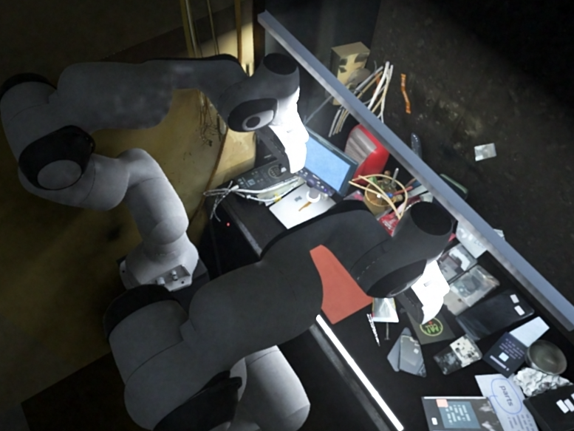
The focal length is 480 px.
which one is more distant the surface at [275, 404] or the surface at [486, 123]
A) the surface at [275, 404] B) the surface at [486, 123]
B
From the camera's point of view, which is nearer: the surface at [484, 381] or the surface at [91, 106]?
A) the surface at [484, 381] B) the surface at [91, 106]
B
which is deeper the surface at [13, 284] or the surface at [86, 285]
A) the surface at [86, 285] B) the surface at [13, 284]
A
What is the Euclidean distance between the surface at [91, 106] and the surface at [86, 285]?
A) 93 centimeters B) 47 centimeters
A
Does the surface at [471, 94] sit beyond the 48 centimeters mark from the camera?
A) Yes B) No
A
